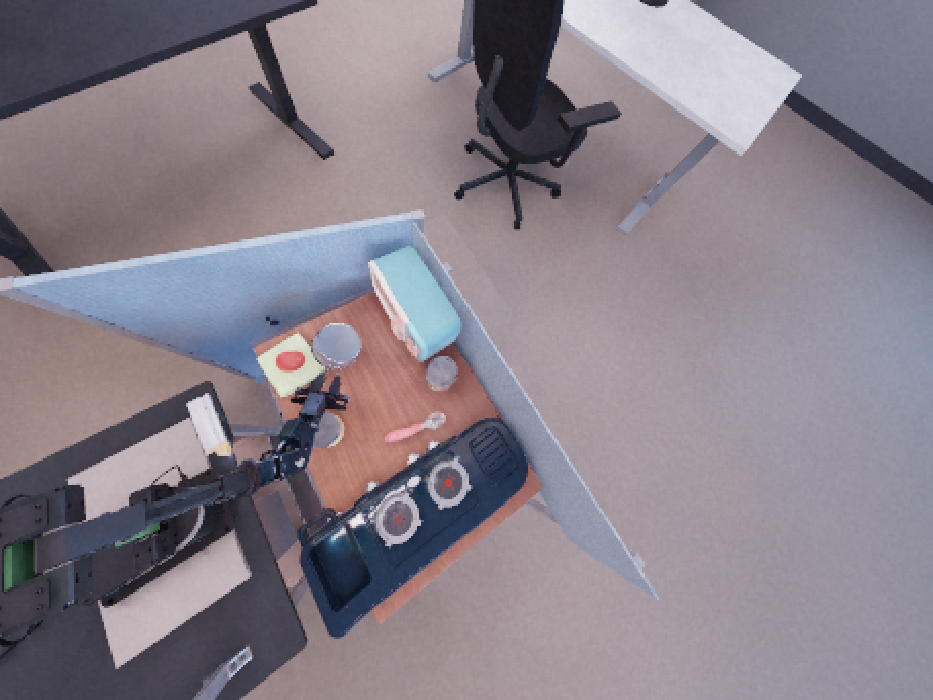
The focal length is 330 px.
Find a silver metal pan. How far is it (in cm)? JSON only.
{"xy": [338, 355], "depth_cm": 65.4}
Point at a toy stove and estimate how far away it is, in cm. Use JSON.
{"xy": [336, 574], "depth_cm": 59.4}
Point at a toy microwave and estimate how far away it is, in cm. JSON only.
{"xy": [408, 275], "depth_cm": 68.2}
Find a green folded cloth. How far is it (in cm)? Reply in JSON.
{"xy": [305, 373], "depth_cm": 71.5}
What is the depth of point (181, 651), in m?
0.54
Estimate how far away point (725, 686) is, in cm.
122.6
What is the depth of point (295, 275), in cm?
74.1
